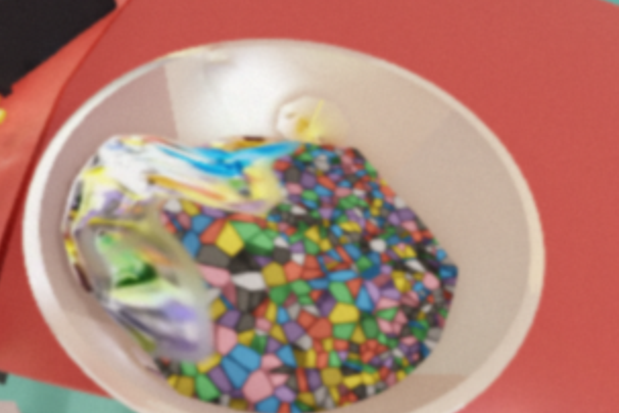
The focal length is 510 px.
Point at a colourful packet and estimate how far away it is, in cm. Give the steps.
Location: (199, 342)
Endpoints: (133, 314), (257, 342)
Apparent size = √((257 − 133)² + (342 − 314)²) = 127 px
True size ≈ 8.9 cm
Depth = focal length × true size ÷ apparent size = 510 × 8.9 ÷ 127 = 35.7 cm
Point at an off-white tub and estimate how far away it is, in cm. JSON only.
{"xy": [225, 97], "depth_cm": 49.2}
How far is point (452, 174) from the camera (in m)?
0.455
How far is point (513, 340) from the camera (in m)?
0.325
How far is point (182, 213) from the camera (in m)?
0.366
